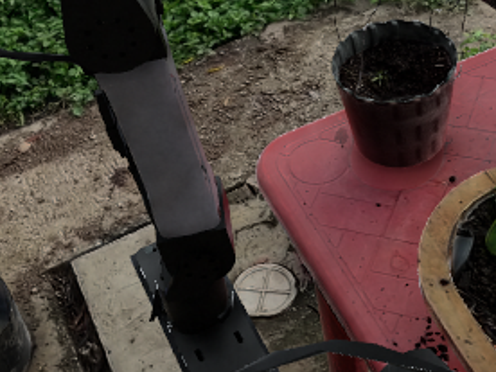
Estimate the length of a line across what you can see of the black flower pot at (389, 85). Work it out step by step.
Actual span ≈ 16.0 cm
Edges: (381, 21), (426, 159)
Span in pixels = √((426 - 381)² + (159 - 21)²) = 145 px
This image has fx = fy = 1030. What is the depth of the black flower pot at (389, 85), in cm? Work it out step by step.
Distance = focal length · actual span / span in pixels = 1030 · 16.0 / 145 = 113.7 cm
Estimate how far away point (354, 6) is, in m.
2.585
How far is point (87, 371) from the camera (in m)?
1.853
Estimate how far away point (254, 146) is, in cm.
221.7
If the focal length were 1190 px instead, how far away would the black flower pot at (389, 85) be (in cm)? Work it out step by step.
Distance = focal length · actual span / span in pixels = 1190 · 16.0 / 145 = 131.3 cm
